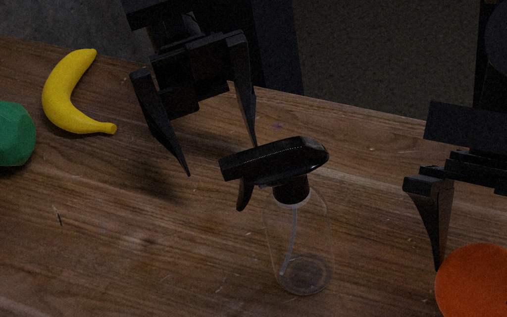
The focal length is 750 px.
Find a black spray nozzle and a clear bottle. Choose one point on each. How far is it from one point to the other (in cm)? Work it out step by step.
Black spray nozzle: at (290, 158), depth ≈ 62.0 cm
Clear bottle: at (294, 227), depth ≈ 65.3 cm
Offset across the image ≈ 6.0 cm
Depth offset = 65.3 − 62.0 = 3.3 cm
Straight-line distance = √(offset across the image² + depth offset²) = √(6.0² + 3.3²) = 6.8 cm
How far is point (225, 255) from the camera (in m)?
0.777
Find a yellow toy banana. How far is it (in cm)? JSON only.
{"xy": [53, 94], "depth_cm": 95.2}
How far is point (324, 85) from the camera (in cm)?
228.9
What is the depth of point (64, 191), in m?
0.879
